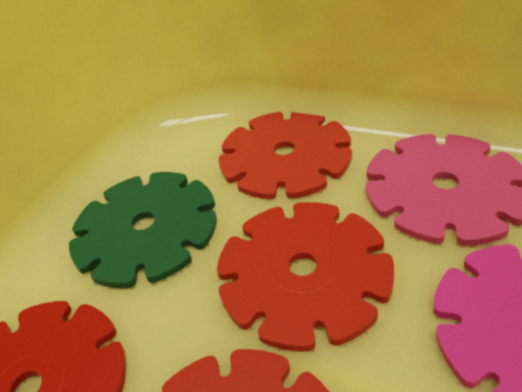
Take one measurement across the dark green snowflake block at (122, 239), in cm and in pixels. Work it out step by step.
Physical span: about 3.3 cm
Endpoints: (74, 264), (212, 195)
Span in the image = sqrt((212 - 74)^2 + (264 - 195)^2) = 154 px
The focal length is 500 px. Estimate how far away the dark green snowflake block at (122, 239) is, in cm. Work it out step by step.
Depth = focal length * physical span / span in the image = 500 * 3.3 / 154 = 10.7 cm
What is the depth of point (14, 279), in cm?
10.5
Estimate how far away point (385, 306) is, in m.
0.087
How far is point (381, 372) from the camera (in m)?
0.078
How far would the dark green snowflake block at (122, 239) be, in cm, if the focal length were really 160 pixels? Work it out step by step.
Depth = focal length * physical span / span in the image = 160 * 3.3 / 154 = 3.4 cm
